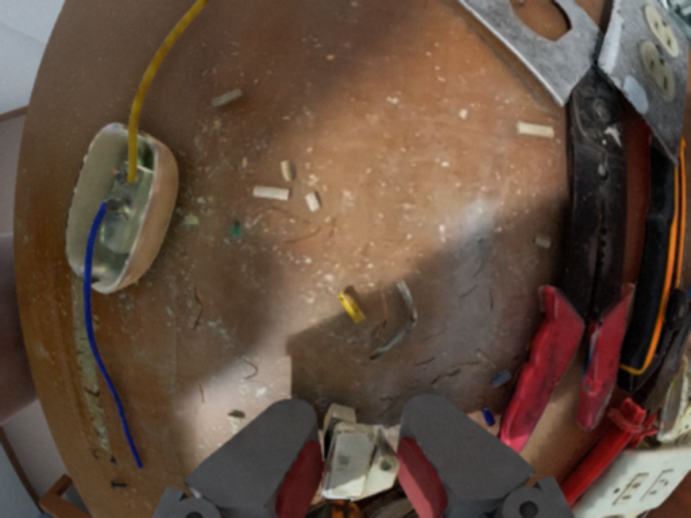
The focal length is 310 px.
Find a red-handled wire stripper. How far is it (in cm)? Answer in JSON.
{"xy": [533, 378], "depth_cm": 11.1}
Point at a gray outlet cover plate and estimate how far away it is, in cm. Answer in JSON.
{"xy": [644, 87], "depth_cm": 8.3}
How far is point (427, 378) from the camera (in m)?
0.12
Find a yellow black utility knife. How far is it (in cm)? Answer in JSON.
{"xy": [653, 331], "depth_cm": 10.1}
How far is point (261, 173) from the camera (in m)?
0.11
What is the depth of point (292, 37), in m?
0.10
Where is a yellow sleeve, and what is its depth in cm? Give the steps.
Pixel: (350, 301)
Endpoints: (341, 291), (361, 322)
Size in pixels = sqrt((361 - 341)**2 + (322 - 291)**2) = 37 px
Physical size ~ 1.4 cm
Depth = focal length * physical size / size in pixels = 310 * 1.4 / 37 = 11.7 cm
